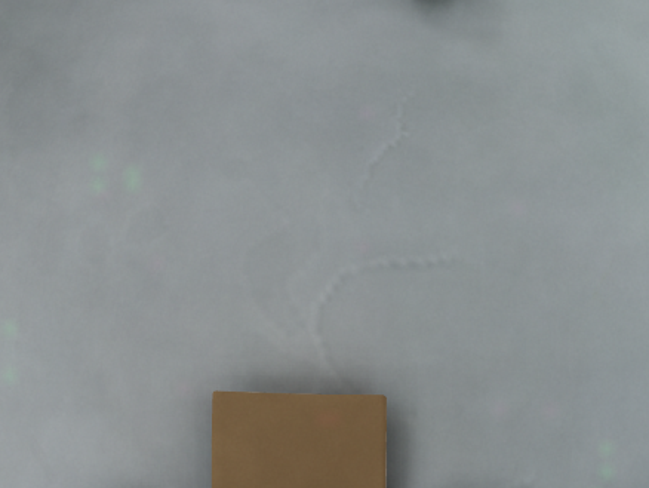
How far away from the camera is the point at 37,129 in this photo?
124 mm

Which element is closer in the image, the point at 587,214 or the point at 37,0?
the point at 587,214

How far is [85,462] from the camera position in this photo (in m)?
0.093

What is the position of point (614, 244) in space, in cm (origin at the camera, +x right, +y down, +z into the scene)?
(7.6, -0.1, 10.5)

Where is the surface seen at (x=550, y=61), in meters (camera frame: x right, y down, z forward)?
(0.068, -0.058, 0.124)

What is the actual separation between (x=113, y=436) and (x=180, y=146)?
7.6cm

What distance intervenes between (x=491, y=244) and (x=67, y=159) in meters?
0.118

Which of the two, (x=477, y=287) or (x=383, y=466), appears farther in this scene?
(x=477, y=287)

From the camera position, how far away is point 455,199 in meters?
0.110

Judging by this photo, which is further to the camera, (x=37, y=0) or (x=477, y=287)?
(x=37, y=0)

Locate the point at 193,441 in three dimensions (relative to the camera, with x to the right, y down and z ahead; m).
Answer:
(-0.030, 0.044, 0.095)

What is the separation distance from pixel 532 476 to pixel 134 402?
94mm

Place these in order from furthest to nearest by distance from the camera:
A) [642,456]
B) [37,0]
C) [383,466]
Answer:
[37,0], [642,456], [383,466]

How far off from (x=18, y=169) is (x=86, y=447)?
0.084 meters

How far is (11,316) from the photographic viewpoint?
4.17 inches

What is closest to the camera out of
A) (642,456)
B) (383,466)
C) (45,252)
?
(383,466)

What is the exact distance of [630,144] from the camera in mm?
114

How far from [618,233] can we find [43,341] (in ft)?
0.504

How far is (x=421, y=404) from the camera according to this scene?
9.5 centimetres

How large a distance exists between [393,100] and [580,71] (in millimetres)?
62

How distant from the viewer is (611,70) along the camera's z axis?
12.3cm

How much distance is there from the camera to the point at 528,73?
0.401 feet

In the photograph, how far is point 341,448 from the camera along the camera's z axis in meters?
0.068
